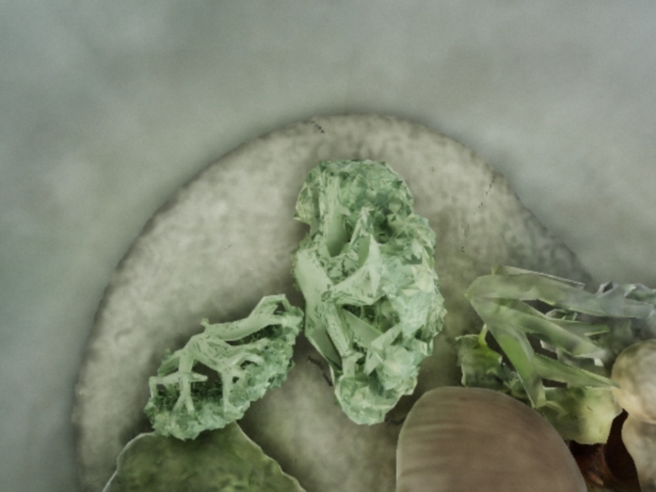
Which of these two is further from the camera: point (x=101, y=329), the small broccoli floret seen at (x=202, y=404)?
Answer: point (x=101, y=329)
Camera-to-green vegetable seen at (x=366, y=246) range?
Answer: 0.111 m
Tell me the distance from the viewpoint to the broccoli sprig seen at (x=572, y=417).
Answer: 0.116 m
